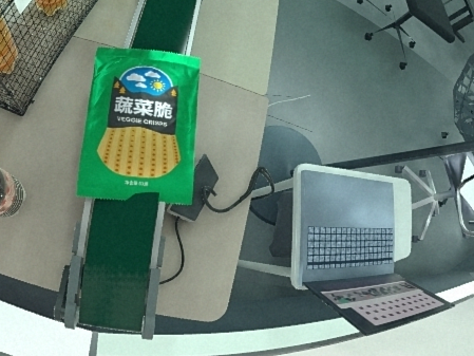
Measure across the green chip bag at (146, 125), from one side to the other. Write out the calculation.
Physical size: about 14.5 cm
Edge pixels: (85, 121), (196, 129)
Size in the image = sqrt((196 - 85)^2 + (129 - 121)^2) = 111 px
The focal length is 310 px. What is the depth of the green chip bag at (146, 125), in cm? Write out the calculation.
Depth = focal length * physical size / size in the image = 310 * 14.5 / 111 = 40.5 cm
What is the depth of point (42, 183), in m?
0.417
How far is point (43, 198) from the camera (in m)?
0.414
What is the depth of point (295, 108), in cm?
154.7
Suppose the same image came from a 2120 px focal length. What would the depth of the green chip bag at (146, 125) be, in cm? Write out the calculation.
Depth = focal length * physical size / size in the image = 2120 * 14.5 / 111 = 276.9 cm
